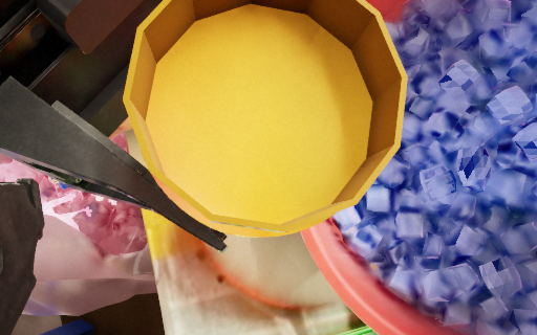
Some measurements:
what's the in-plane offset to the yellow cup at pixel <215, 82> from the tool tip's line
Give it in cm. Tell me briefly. Shift 1.8 centimetres left and 1.4 centimetres up.
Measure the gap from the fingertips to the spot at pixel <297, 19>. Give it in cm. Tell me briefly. approx 6.7 centimetres
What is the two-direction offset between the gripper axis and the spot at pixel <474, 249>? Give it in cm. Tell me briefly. Approximately 10.3 centimetres right and 9.0 centimetres down.
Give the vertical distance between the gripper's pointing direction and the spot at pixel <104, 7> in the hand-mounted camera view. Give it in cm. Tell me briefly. Go 3.1 centimetres up.
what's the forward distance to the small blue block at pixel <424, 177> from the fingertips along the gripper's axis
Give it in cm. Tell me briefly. 15.8 centimetres ahead.
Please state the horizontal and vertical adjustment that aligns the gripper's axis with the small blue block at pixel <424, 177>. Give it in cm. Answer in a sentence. It's 8.1 centimetres right and 6.0 centimetres down in the gripper's frame.
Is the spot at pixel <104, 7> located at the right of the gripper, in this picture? No.
